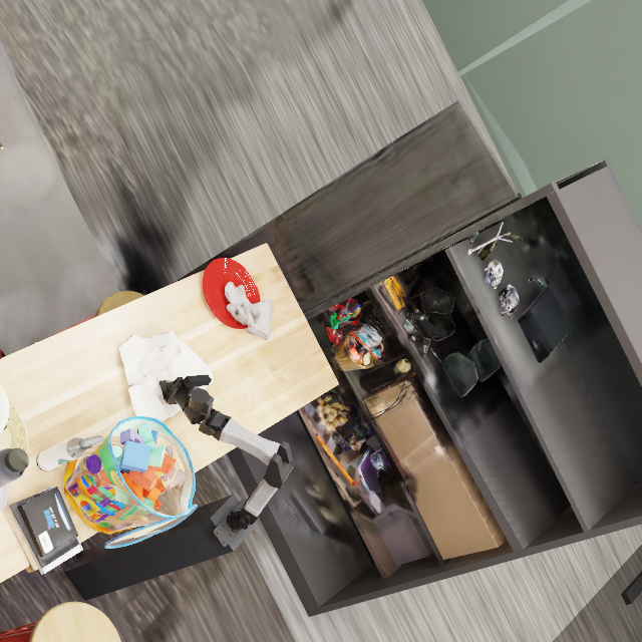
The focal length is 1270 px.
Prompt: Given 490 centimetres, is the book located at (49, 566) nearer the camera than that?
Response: Yes

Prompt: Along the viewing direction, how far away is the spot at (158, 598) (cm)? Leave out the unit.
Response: 511

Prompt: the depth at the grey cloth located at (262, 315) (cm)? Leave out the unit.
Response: 453

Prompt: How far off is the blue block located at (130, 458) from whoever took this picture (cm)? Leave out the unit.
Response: 364

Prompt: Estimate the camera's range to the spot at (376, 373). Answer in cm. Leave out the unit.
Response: 518

